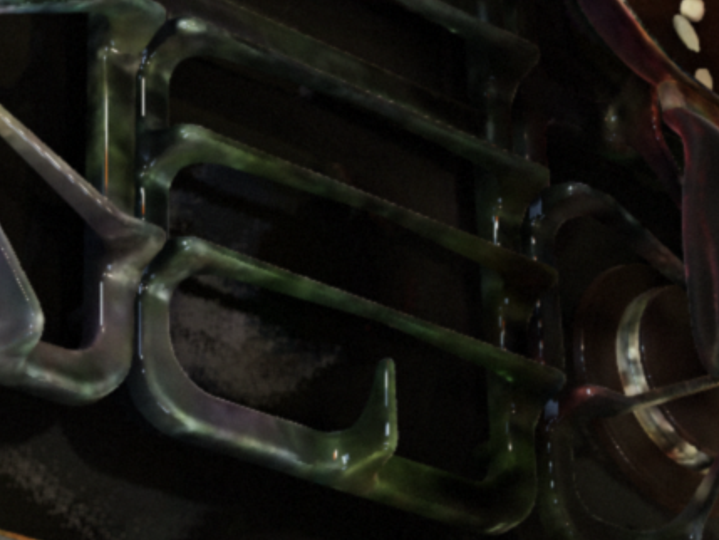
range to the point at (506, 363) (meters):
1.2
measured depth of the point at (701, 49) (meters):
1.4
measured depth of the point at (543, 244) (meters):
1.3
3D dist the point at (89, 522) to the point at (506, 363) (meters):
0.2
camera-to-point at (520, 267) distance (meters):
1.3
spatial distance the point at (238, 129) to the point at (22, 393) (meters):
0.2
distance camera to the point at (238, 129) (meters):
1.3
